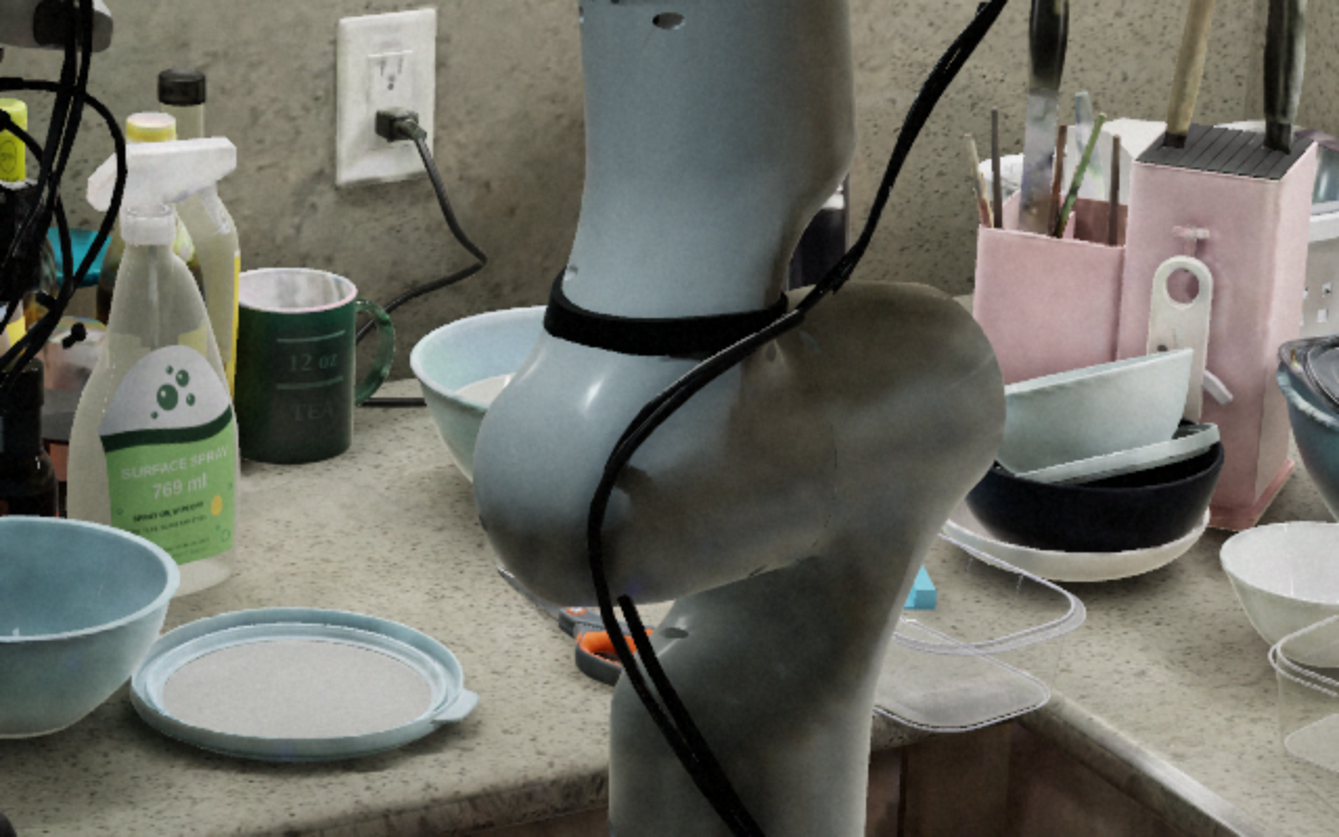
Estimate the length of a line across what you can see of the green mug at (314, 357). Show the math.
Physical size: about 13.3 cm
Endpoints: (309, 464), (319, 270)
Apparent size = sqrt((319 - 309)^2 + (464 - 270)^2) = 194 px
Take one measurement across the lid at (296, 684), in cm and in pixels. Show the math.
Physical size: about 19.0 cm
Endpoints: (129, 684), (462, 684)
Apparent size = 462 - 129 = 333 px
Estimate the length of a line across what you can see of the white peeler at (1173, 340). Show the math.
Physical size: about 3.9 cm
Endpoints: (1146, 345), (1207, 335)
Apparent size = sqrt((1207 - 1146)^2 + (345 - 335)^2) = 62 px
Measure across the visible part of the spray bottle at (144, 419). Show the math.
Physical size: about 9.9 cm
Endpoints: (73, 419), (236, 419)
Apparent size = 236 - 73 = 163 px
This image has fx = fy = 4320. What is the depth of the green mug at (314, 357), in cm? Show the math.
Distance from the camera = focal length * physical size / apparent size = 4320 * 13.3 / 194 = 296.2 cm
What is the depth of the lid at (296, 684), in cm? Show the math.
Distance from the camera = focal length * physical size / apparent size = 4320 * 19.0 / 333 = 246.5 cm
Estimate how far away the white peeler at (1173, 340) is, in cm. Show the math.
Distance from the camera = focal length * physical size / apparent size = 4320 * 3.9 / 62 = 271.7 cm
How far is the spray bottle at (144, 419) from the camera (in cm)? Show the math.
Distance from the camera = focal length * physical size / apparent size = 4320 * 9.9 / 163 = 262.4 cm
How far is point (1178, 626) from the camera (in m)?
2.616
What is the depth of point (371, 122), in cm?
288.9
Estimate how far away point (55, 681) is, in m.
2.343
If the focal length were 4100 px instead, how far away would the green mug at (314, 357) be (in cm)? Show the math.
Distance from the camera = focal length * physical size / apparent size = 4100 * 13.3 / 194 = 281.1 cm
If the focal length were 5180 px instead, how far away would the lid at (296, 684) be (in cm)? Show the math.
Distance from the camera = focal length * physical size / apparent size = 5180 * 19.0 / 333 = 295.6 cm
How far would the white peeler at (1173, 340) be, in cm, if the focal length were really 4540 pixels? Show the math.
Distance from the camera = focal length * physical size / apparent size = 4540 * 3.9 / 62 = 285.6 cm
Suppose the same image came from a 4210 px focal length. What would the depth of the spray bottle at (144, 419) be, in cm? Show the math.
Distance from the camera = focal length * physical size / apparent size = 4210 * 9.9 / 163 = 255.7 cm
